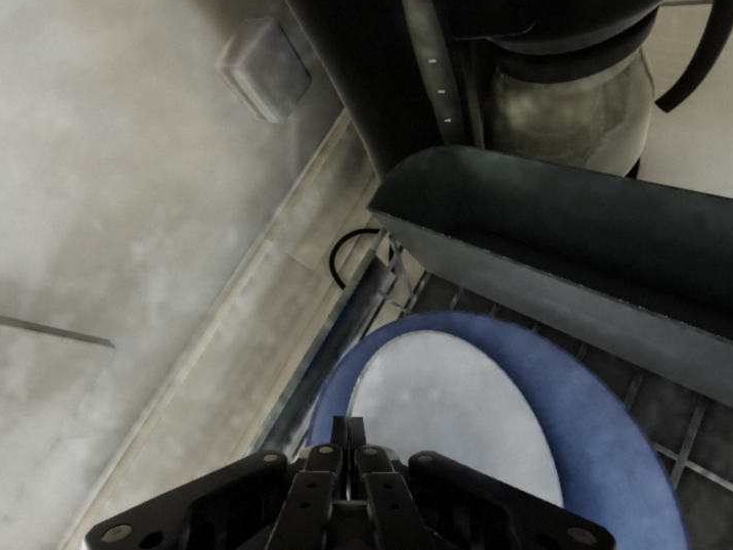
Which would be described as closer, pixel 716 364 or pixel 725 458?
pixel 716 364

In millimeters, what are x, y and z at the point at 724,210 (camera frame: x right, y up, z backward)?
(158, 31, -166)

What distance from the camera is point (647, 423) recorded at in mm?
255

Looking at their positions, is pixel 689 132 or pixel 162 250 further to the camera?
pixel 689 132

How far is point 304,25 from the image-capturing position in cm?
20.6

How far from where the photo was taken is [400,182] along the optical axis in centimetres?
24.6

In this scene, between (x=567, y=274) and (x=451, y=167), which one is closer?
(x=451, y=167)

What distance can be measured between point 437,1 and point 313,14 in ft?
0.248

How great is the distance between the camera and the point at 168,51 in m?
0.218

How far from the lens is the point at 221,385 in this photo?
36.2 centimetres

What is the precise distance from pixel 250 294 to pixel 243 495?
0.242 metres

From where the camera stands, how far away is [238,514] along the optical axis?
0.119 m

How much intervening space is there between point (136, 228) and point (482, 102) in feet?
0.993

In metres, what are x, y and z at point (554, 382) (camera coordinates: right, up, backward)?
(0.113, -0.063, -0.234)

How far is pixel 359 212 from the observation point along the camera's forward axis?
0.427 metres

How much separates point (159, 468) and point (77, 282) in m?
0.203

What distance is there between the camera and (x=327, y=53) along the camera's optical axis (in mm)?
216

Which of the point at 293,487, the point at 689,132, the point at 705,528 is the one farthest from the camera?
the point at 689,132

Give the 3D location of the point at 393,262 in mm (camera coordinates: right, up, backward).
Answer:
(19, 14, -289)

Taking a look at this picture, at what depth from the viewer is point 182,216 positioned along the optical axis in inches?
10.84

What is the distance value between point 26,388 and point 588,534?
30.3 cm

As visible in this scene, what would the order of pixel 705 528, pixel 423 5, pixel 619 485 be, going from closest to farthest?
pixel 423 5
pixel 619 485
pixel 705 528

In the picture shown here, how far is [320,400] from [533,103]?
226mm
